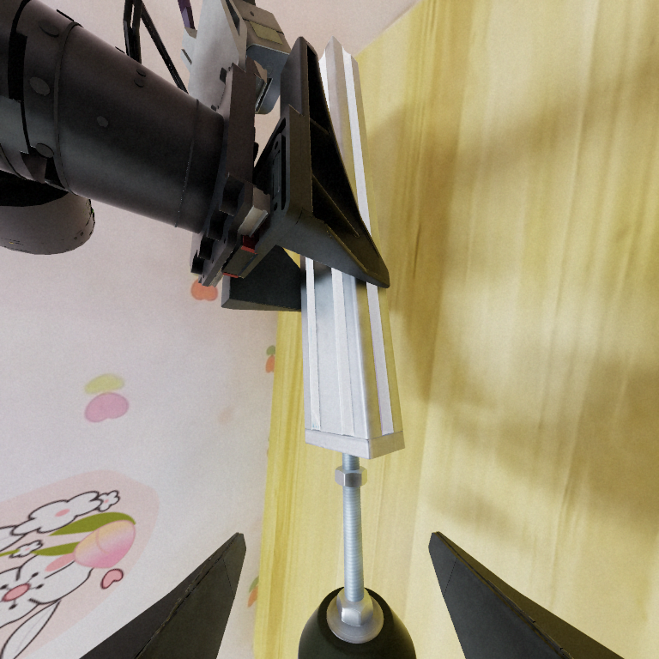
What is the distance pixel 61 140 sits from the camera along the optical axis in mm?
79

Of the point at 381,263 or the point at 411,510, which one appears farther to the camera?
the point at 411,510

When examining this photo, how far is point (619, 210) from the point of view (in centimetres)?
15.5

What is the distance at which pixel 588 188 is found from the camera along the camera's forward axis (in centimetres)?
16.4

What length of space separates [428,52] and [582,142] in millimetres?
187

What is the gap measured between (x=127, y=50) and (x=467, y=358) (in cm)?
27.6

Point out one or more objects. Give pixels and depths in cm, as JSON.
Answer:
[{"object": "aluminium post", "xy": [357, 382], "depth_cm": 12.4}]

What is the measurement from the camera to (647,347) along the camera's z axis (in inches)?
5.74

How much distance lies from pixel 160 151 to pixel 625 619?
0.361m

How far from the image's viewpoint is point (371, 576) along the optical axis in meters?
0.276

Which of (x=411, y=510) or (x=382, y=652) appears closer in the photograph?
(x=382, y=652)

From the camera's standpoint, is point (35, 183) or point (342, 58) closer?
point (35, 183)

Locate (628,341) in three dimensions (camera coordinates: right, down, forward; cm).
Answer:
(19.1, 0.7, 15.1)

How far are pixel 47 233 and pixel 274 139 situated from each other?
0.141 meters

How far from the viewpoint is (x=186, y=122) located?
0.307ft

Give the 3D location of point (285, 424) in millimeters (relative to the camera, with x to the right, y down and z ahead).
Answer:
(-74, 158, 394)

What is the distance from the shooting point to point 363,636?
0.358 feet

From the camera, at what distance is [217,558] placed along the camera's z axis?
77mm
